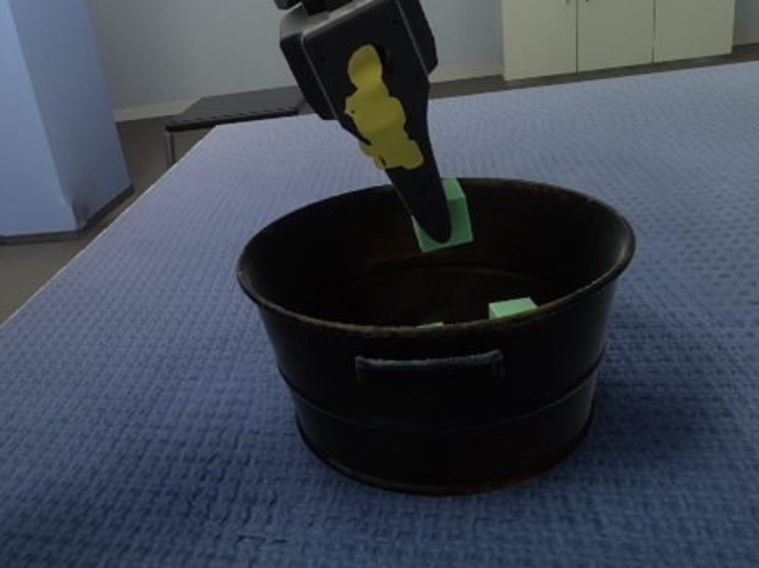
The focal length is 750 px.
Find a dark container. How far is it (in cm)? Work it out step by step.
Position in the image: (507, 374)
Edge pixels: (268, 337), (607, 337)
Size in pixels = 607 − 268 = 339 px
True size ≈ 13.7 cm
Distance from the camera = focal length × true size / size in pixels = 750 × 13.7 / 339 = 30.3 cm
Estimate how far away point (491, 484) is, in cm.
30.5
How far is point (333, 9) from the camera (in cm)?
24.7
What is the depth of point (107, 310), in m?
0.54
